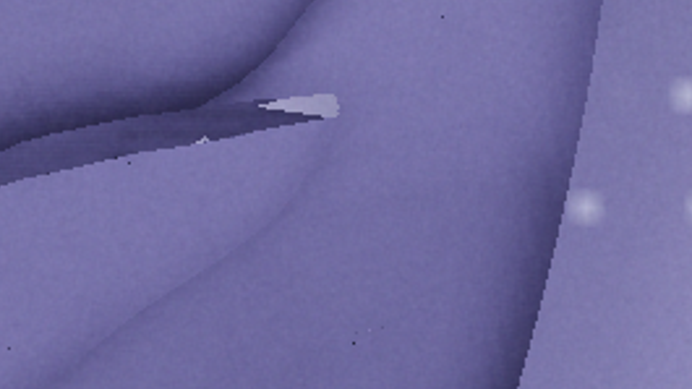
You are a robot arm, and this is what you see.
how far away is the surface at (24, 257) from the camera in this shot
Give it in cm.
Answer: 4.0 centimeters.
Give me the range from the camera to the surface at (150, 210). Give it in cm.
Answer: 4.0 centimeters.
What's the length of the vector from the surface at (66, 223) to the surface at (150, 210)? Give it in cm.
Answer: 0.3 centimeters.
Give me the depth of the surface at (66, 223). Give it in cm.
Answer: 4.0 centimeters.
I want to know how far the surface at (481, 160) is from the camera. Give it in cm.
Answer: 3.6 centimeters.
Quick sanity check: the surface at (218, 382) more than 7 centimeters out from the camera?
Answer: No.
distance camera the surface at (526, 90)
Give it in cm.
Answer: 3.7 centimeters.
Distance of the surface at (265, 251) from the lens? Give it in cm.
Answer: 3.8 centimeters.
